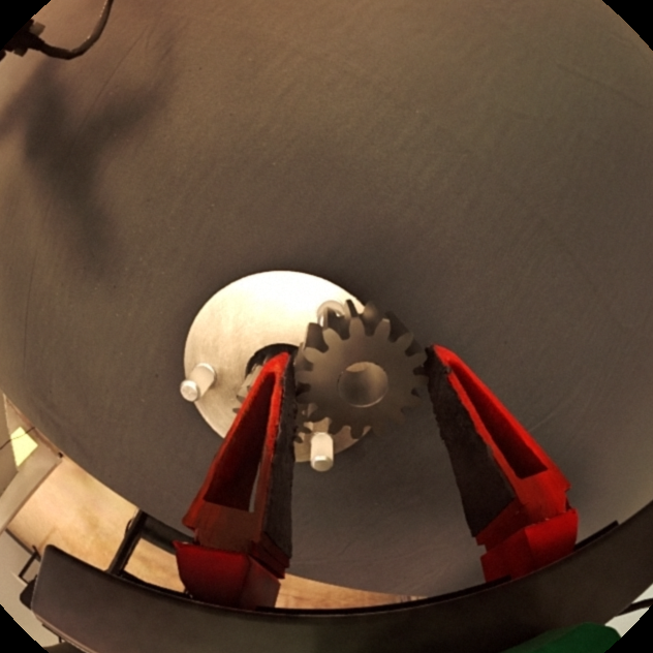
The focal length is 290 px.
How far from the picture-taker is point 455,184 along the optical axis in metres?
0.158

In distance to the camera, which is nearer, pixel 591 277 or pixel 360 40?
pixel 360 40

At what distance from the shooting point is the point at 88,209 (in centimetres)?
15.6

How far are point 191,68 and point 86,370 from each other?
249mm

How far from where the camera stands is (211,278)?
0.569 feet

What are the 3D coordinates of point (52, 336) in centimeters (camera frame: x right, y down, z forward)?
(-24.6, 0.9, 18.3)

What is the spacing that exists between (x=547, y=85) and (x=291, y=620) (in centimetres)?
30.6

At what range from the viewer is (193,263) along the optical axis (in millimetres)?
171

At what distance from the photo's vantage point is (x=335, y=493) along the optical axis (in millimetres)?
222

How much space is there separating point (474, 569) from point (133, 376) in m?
0.485

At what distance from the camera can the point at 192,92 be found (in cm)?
13.8

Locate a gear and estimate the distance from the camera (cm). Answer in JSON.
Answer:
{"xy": [376, 381], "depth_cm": 9.8}

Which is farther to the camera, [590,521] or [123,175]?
[590,521]

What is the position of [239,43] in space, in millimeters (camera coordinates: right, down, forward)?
(-59, -191, 128)

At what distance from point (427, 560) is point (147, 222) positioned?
0.438 m

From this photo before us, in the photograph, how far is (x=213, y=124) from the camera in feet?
0.479

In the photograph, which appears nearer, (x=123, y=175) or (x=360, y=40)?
(x=360, y=40)

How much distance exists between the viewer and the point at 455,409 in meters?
0.070
